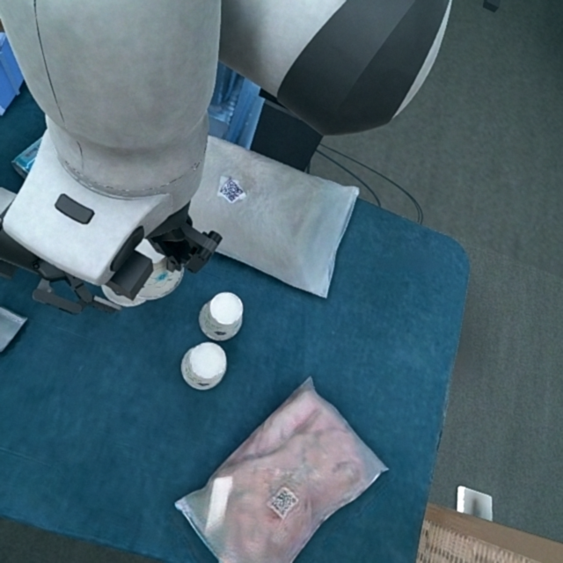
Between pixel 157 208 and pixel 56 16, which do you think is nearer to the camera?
pixel 56 16

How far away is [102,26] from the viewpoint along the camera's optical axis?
0.151m

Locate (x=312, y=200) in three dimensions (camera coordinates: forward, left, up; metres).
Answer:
(0.842, -0.058, 0.150)

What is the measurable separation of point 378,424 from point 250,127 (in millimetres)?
905

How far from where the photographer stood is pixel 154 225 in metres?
0.287

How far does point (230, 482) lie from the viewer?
666 mm

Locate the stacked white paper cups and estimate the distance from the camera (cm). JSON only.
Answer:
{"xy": [207, 374], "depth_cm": 67.0}

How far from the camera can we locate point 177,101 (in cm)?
19.4

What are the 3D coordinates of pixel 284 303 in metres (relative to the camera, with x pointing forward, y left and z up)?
(0.812, -0.005, -0.038)

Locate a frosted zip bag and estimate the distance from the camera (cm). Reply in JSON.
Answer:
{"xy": [297, 462], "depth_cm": 68.6}

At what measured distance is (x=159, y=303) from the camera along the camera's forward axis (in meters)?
0.760

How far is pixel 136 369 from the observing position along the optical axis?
72.2cm

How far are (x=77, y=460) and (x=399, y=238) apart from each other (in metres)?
0.678

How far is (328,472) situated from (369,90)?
60.7 cm

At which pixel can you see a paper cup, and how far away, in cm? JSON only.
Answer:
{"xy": [226, 305], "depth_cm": 70.6}

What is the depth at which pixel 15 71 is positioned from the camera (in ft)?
2.565

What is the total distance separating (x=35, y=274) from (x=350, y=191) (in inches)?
22.44

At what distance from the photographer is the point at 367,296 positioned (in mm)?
854

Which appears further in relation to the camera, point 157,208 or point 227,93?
point 227,93
